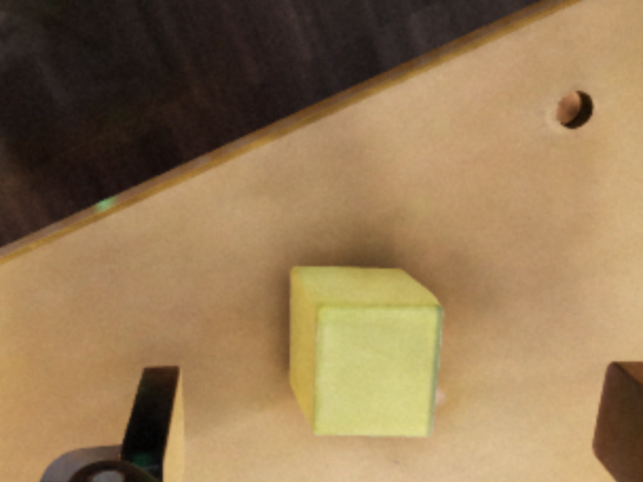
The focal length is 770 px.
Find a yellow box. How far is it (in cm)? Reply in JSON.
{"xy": [373, 375], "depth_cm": 17.7}
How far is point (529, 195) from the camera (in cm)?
19.3
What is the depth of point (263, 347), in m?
0.206
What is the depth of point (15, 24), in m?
0.847
